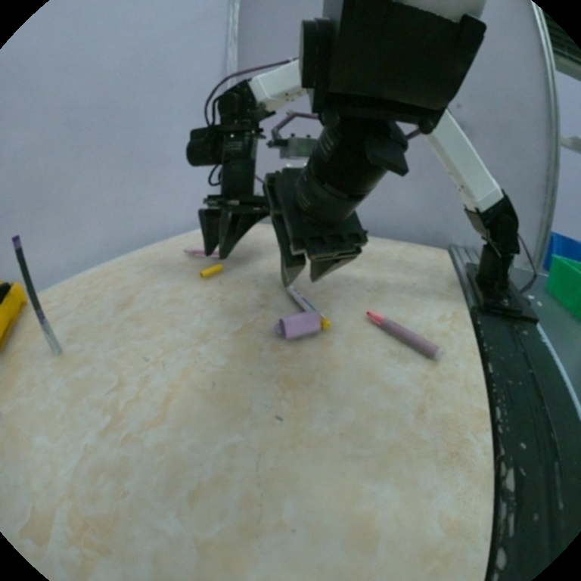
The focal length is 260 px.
Query: For this image, is the purple pen cap at pixel x=292, y=328 less than 130mm away from the camera?
Result: nope
Query: For this image, is the black pen at pixel x=30, y=291 less than 100mm away from the camera?
Result: nope
Query: For this image, is the surface at x=321, y=69 less than 180mm away from the camera?
Result: yep
Query: For this image, is the surface at x=262, y=555 less than 61mm away from the camera?
Result: nope
